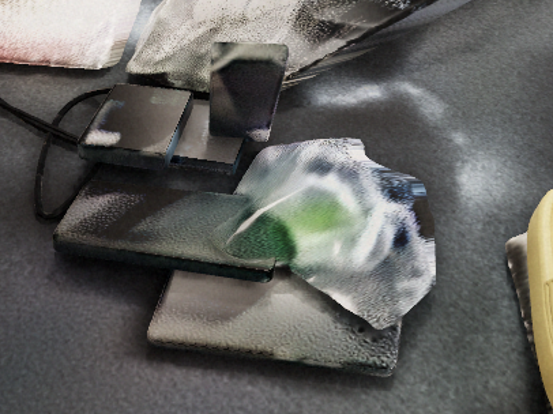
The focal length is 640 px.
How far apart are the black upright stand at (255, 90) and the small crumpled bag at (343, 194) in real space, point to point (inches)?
4.2 inches
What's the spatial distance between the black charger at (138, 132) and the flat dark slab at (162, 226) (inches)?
3.8 inches
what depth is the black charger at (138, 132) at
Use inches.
20.5 inches
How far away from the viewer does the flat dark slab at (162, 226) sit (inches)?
18.5 inches
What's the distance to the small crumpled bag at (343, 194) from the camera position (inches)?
20.2 inches
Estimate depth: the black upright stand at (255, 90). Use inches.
18.8 inches
